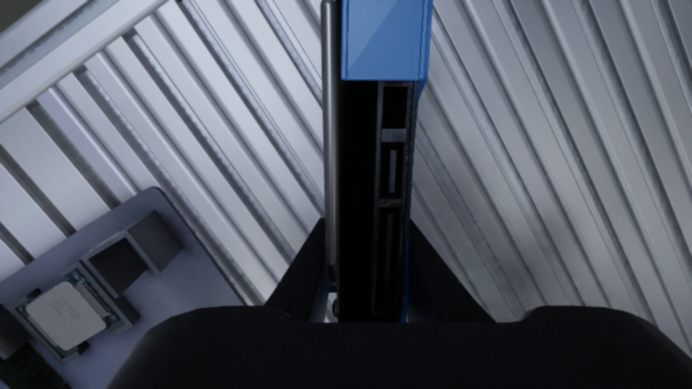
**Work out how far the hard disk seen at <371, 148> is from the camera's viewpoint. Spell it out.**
one hundred one millimetres

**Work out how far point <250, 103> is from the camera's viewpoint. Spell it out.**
two hundred sixty-four millimetres

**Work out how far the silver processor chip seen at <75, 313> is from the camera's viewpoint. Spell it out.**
two hundred seventy-three millimetres

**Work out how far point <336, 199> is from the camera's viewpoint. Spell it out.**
one hundred four millimetres

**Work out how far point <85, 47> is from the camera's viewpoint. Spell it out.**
two hundred forty-two millimetres

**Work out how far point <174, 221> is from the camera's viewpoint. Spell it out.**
two hundred sixty-eight millimetres

